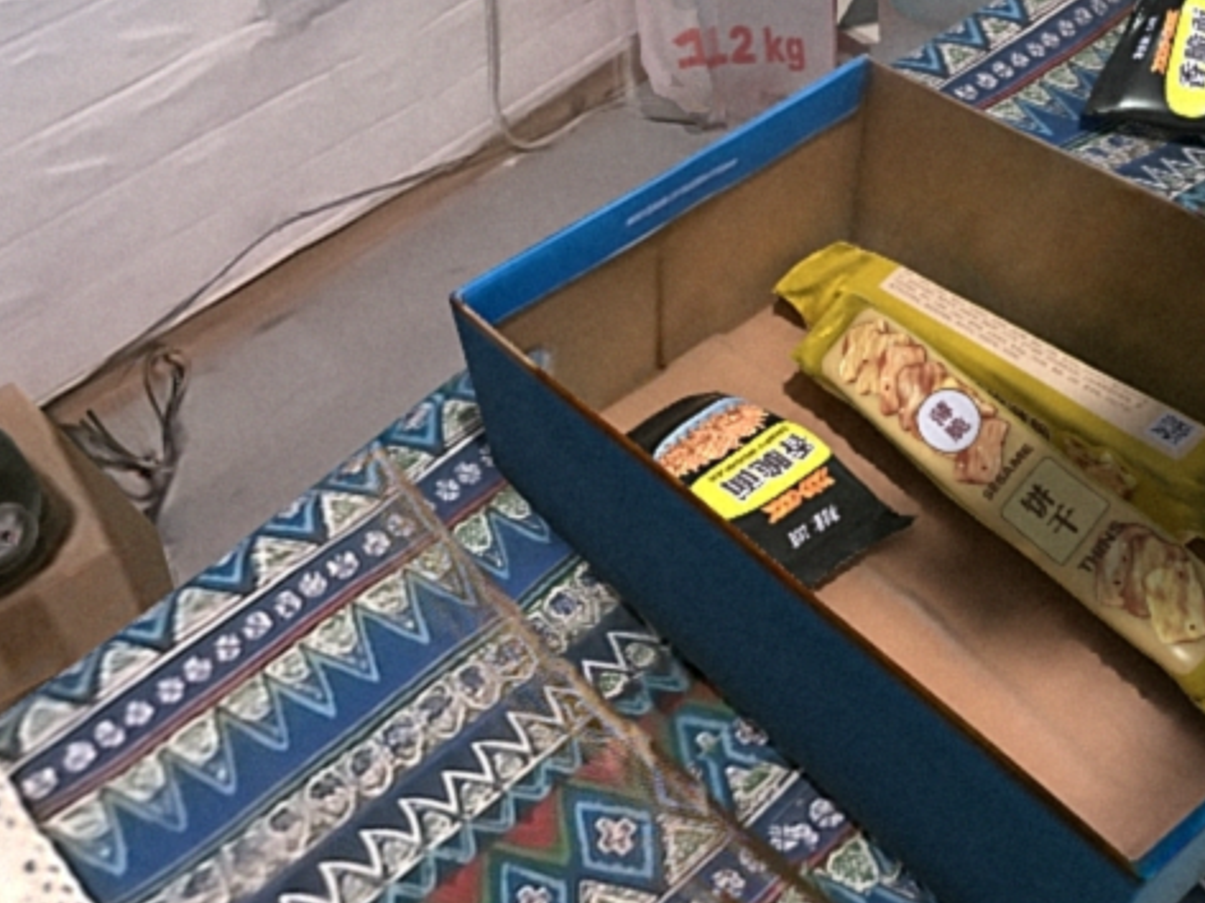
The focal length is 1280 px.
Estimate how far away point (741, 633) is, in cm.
45.9
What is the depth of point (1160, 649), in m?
0.460
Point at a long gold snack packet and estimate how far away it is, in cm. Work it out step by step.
Pixel: (1152, 577)
Endpoints: (1014, 545), (1077, 466)
Apparent size = √((1077 − 1014)² + (545 − 466)²) = 101 px
Real size ≈ 4.1 cm
Distance = focal length × real size ÷ apparent size = 1280 × 4.1 ÷ 101 = 52.0 cm
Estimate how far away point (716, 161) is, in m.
0.557
